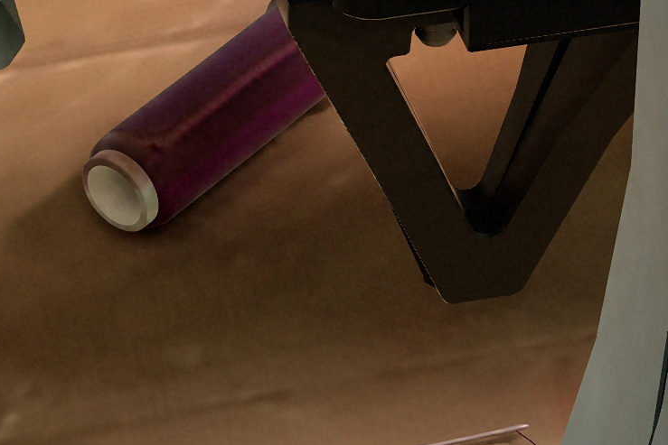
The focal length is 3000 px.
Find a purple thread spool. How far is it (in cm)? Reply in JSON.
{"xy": [239, 119], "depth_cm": 56.0}
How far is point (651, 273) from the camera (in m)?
0.204
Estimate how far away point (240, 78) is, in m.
0.563
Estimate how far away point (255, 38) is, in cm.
57.2
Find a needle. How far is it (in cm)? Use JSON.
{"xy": [507, 431], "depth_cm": 50.8}
